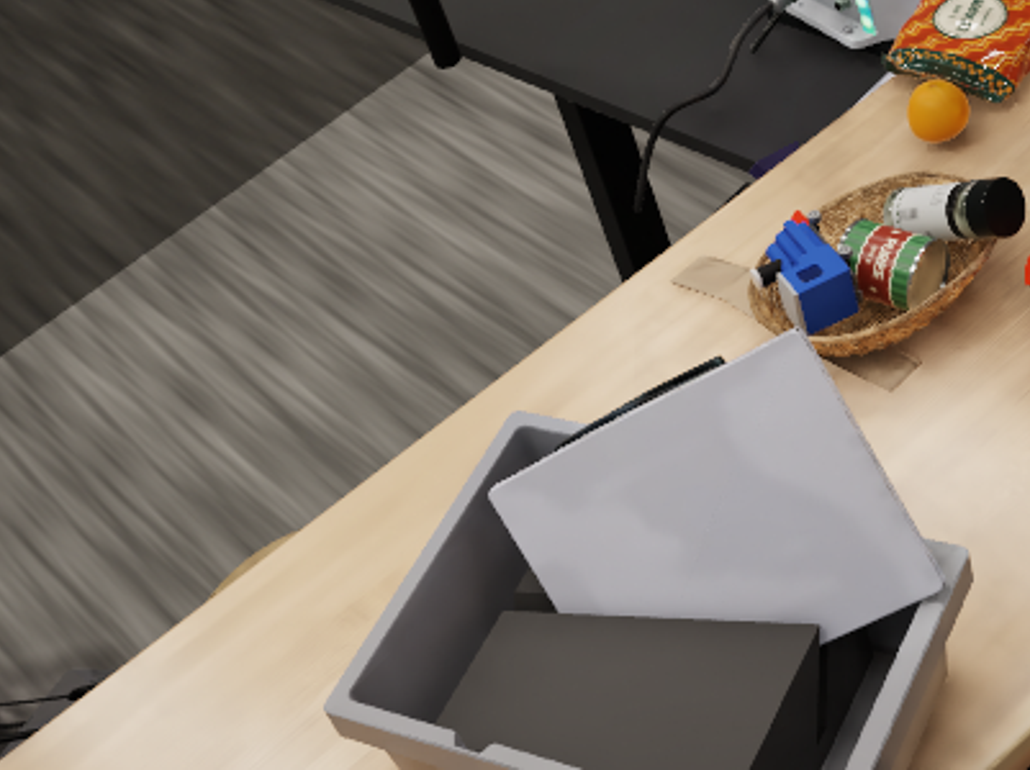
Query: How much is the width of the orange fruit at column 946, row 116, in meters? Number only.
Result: 0.06
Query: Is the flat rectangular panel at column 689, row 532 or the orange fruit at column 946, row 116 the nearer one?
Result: flat rectangular panel
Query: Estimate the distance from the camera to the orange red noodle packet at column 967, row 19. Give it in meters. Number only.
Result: 1.91
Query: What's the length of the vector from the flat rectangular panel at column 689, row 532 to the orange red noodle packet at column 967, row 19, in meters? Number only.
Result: 0.74
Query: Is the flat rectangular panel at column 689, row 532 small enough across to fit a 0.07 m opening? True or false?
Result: False.
